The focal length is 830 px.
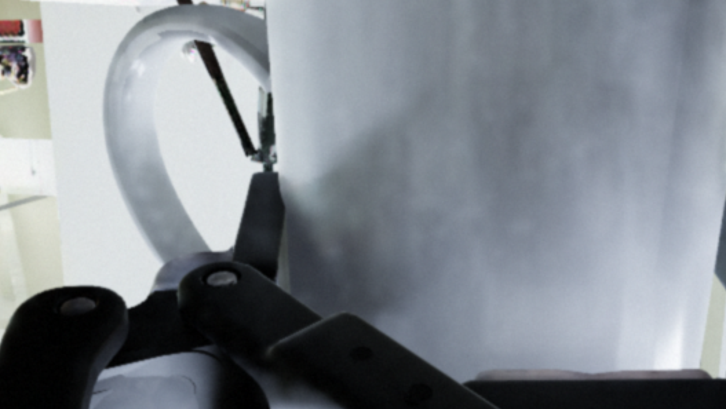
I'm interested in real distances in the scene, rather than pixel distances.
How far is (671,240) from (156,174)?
0.352ft

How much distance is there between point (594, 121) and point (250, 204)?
61mm

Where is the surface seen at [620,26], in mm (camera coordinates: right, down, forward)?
(34, -23, 108)

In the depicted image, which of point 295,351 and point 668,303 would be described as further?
point 668,303

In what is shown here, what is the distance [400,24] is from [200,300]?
0.151 feet

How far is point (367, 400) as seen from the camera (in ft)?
0.286

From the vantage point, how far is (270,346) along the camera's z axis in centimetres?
10.1

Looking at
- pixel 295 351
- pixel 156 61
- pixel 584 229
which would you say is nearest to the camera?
pixel 295 351

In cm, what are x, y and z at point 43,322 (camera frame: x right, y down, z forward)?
(-4.1, 1.5, 10.6)

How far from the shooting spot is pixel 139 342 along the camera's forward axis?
0.367ft

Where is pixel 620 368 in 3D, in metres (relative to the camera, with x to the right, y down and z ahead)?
(0.039, 0.025, 0.123)

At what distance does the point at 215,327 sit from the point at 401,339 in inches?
1.20

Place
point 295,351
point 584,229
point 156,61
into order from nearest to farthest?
point 295,351, point 584,229, point 156,61

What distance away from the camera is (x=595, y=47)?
109 mm

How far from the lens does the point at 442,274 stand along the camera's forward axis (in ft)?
0.390

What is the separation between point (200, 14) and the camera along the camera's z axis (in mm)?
159

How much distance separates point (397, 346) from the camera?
0.095 meters

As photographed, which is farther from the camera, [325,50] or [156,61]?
[156,61]

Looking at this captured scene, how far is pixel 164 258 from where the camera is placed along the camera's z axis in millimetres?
173

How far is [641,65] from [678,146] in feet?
0.047

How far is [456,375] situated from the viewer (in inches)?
4.81
